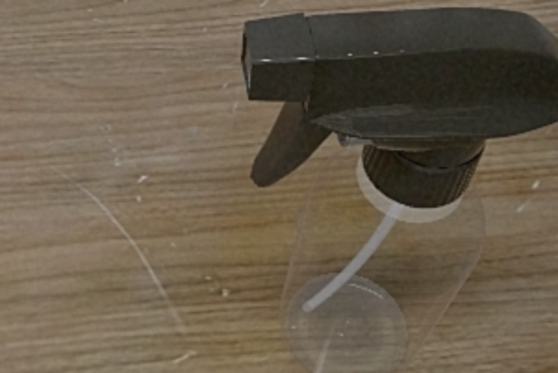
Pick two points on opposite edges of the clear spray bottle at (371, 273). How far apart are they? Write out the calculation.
Actual size ~ 5.6 cm
Edge pixels: (293, 249), (453, 298)
Apparent size = sqrt((453 - 293)**2 + (298 - 249)**2) = 167 px
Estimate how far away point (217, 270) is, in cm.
34.6
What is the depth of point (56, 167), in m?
0.379
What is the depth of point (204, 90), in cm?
41.0
